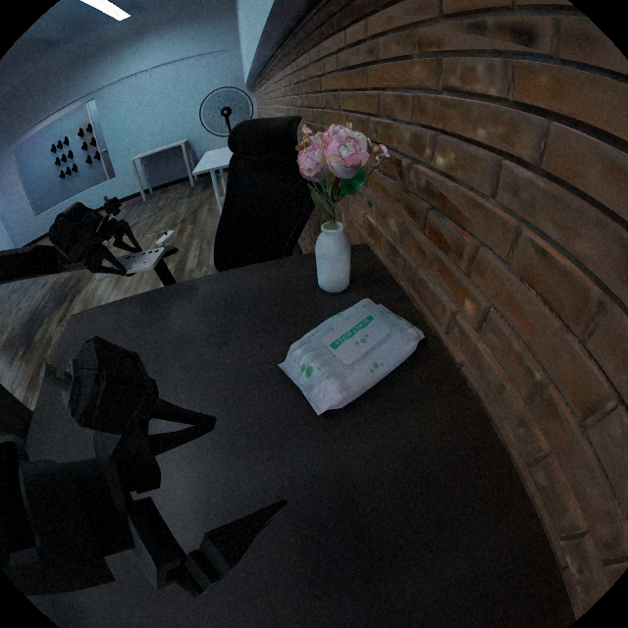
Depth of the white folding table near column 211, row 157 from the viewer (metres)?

1.737 m

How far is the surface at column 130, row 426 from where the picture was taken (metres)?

0.080 m

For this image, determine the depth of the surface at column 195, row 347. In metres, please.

0.454 m

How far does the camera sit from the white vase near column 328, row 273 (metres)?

0.496 m

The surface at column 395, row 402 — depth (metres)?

0.361 m

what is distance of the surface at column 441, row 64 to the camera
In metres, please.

0.239 m

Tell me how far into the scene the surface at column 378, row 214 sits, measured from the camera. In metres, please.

0.583 m

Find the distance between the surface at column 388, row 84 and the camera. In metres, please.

0.369 m

